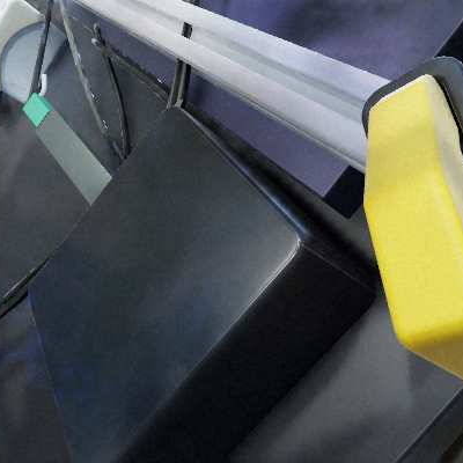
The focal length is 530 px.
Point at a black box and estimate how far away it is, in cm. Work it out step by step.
Position in the image: (148, 314)
Opposite edges: (62, 423), (283, 192)
Size in pixels = sqrt((283 - 62)**2 + (423 - 192)**2) = 320 px
Physical size ~ 11.8 cm
Distance = focal length * physical size / size in pixels = 530 * 11.8 / 320 = 19.5 cm
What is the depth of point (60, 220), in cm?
37.1
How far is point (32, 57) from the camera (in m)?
0.479
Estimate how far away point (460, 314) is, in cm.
7.9
